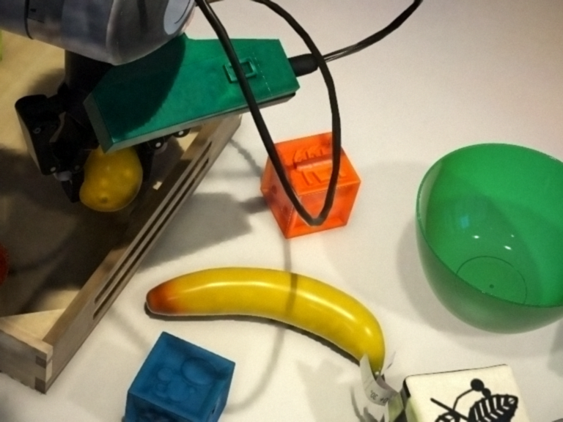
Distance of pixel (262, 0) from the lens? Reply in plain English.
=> Maybe 89.0 cm.
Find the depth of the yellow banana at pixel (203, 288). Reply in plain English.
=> About 93.5 cm from the camera.
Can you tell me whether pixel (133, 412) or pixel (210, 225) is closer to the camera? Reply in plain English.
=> Pixel (133, 412) is nearer.
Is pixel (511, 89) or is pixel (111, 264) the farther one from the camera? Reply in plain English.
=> Pixel (511, 89).
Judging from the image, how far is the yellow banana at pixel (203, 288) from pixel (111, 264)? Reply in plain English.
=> Roughly 7.0 cm in a straight line.
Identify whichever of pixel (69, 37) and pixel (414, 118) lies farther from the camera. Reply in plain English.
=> I think pixel (414, 118).
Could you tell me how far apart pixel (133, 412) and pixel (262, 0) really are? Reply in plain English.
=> About 29.0 cm apart.
